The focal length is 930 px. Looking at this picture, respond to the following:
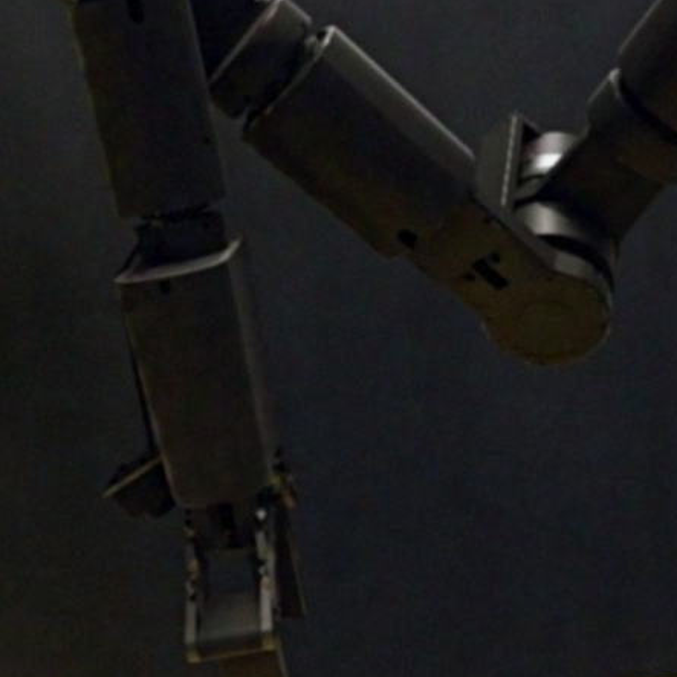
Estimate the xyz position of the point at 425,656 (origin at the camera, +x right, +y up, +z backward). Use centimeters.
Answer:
(11.3, -40.9, -120.2)

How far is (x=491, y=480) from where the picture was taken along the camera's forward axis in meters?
1.18

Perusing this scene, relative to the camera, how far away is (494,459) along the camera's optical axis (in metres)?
1.18

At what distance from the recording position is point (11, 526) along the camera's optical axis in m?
1.08

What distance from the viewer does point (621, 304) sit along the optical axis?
3.960 ft

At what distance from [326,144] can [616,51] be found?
0.86 m

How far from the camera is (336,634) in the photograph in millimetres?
1180

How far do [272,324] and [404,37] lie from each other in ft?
1.18

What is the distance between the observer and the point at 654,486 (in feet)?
4.18

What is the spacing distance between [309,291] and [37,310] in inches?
11.89

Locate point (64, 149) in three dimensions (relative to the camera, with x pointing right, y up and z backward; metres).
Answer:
(-0.293, 0.204, -1.005)

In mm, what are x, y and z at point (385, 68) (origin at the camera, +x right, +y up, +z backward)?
(54, 307, -1051)

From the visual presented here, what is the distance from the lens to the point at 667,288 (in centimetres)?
122.9

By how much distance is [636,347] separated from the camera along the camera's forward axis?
1.23 metres

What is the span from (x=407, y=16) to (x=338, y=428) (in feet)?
1.59

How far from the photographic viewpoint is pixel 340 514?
1145mm

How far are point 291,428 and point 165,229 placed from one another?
75.9cm
